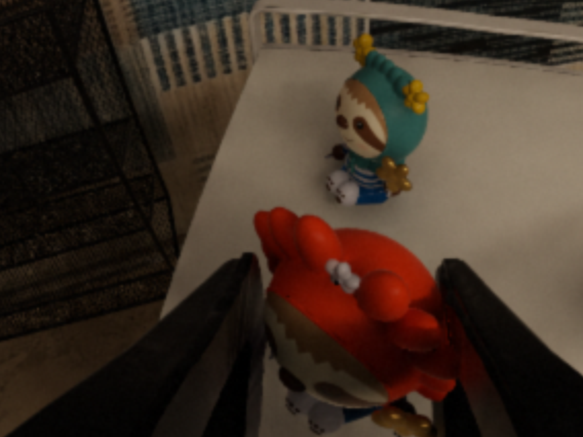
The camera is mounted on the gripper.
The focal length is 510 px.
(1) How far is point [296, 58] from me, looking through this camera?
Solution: 21.1 cm
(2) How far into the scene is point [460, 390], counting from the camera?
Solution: 7.1 cm
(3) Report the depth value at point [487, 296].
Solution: 6.4 cm
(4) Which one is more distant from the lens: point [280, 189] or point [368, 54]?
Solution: point [280, 189]
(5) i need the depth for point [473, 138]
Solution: 17.2 cm
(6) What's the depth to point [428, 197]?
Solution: 15.7 cm
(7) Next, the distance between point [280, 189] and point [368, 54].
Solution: 5.4 cm
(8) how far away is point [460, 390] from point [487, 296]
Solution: 1.8 cm
